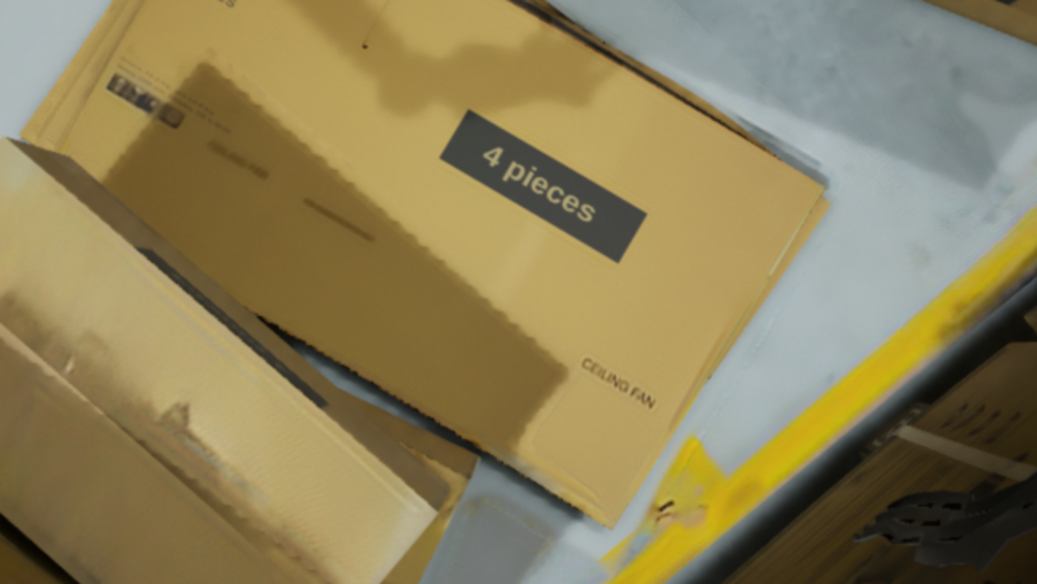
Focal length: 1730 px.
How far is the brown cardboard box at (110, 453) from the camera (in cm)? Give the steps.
Real span ≈ 31.3 cm
Endpoints: (34, 542), (241, 303)
Span in the image = sqrt((241 - 34)^2 + (542 - 303)^2) = 316 px
Depth = focal length * real span / span in the image = 1730 * 31.3 / 316 = 171.4 cm
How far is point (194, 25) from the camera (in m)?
2.090
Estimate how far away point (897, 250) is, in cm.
207.1
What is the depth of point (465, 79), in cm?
206.8
